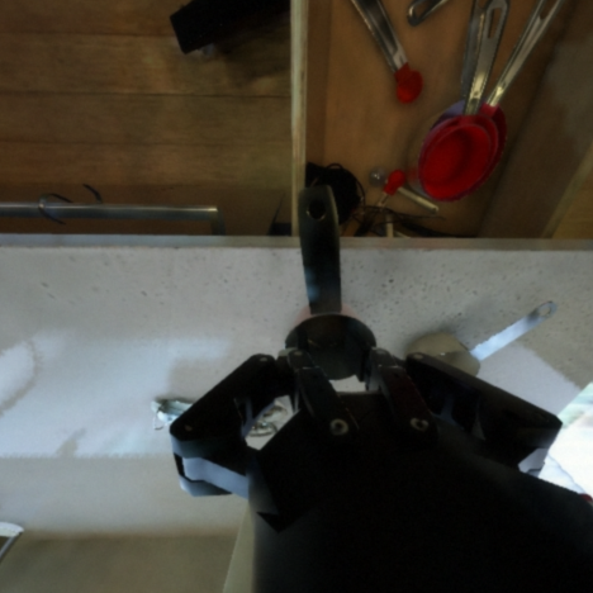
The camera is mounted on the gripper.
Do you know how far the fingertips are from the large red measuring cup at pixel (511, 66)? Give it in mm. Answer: 278 mm
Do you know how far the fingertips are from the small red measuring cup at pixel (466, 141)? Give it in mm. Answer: 268 mm
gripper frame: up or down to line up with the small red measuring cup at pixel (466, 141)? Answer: up
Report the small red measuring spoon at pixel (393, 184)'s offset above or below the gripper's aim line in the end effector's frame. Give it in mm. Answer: up by 133 mm
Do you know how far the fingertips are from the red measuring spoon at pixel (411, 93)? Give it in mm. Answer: 270 mm
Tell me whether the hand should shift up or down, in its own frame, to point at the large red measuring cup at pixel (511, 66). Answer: up
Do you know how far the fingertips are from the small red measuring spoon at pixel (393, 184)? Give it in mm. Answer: 222 mm
